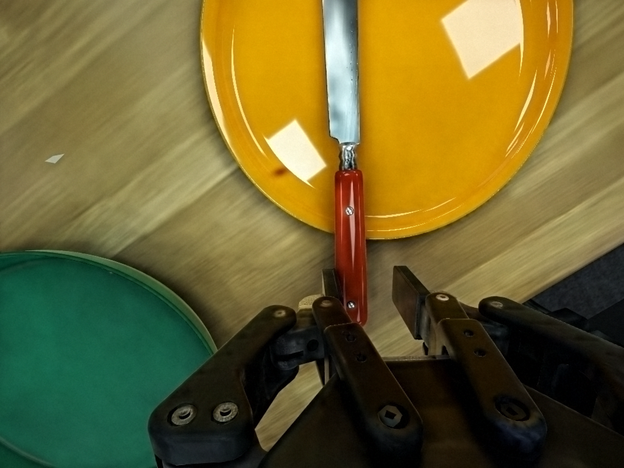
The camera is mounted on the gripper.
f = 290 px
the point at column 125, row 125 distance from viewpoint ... 15.1 centimetres
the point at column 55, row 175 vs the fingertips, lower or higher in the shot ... higher
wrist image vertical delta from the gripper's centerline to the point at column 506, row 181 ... 5.5 centimetres up
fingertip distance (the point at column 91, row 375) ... 18.3 centimetres
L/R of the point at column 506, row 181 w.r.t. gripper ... right
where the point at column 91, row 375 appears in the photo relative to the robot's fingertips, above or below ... below
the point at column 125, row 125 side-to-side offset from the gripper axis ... 12.6 centimetres to the left
